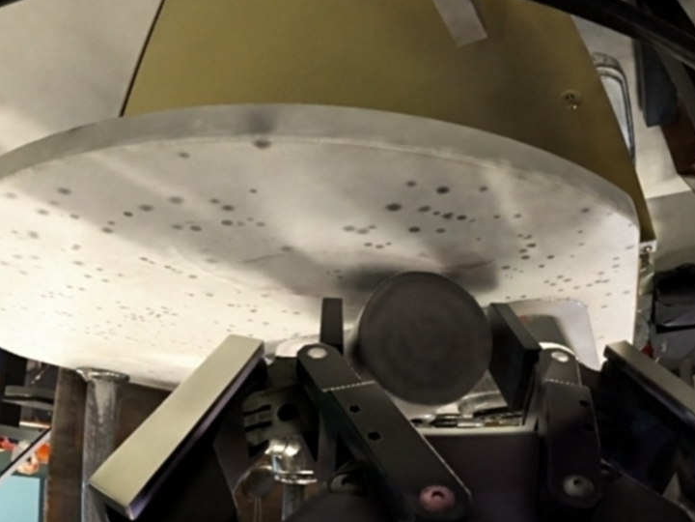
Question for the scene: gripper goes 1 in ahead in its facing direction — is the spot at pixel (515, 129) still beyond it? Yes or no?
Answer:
yes
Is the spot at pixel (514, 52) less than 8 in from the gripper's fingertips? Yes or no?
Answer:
yes
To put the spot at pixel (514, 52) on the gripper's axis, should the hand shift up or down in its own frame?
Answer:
up
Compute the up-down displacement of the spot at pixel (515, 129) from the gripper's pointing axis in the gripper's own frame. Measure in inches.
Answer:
up by 2.6 in
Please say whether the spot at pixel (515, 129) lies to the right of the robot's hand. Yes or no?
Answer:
yes
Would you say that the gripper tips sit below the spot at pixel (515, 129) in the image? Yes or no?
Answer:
yes
